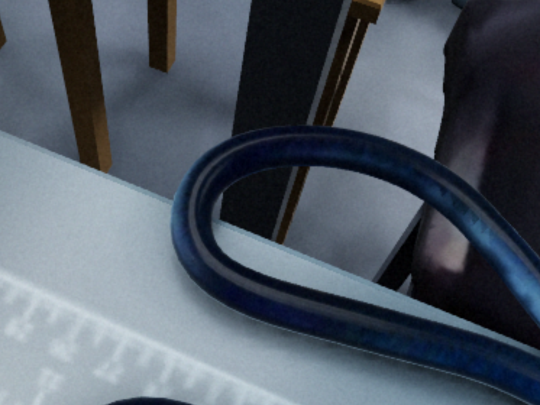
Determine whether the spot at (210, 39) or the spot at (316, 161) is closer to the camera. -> the spot at (316, 161)
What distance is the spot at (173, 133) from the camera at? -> 1.007 meters
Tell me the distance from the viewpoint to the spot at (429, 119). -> 1.080 meters
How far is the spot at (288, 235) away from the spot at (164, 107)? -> 0.272 meters
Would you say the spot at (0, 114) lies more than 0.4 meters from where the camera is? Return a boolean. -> true
